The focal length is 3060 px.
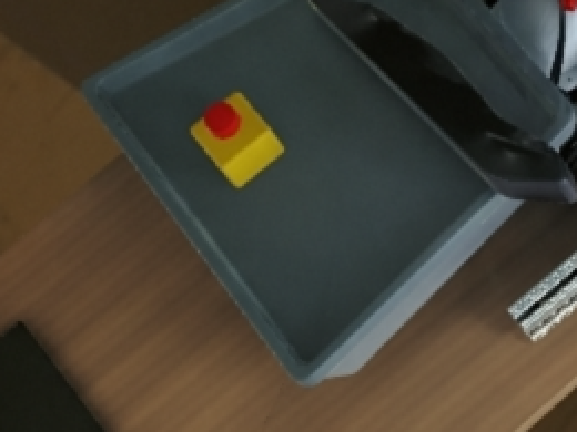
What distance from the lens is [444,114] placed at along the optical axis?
325.3 centimetres

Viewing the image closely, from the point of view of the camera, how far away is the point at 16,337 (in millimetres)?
3566

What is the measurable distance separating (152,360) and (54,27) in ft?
4.011

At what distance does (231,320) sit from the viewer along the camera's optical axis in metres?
3.517

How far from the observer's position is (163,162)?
341.9 cm

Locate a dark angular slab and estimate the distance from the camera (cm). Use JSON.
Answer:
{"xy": [504, 169], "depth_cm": 319.8}

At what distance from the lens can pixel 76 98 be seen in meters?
4.590

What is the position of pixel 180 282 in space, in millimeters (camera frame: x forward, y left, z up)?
(3554, 125, -77)

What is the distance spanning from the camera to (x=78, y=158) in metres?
4.552

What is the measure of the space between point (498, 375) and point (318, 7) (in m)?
0.454

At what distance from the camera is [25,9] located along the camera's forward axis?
467.4 cm

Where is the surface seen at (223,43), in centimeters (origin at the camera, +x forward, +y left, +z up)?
(345.5, 7.4, 19.5)

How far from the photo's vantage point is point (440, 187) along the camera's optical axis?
330.8cm
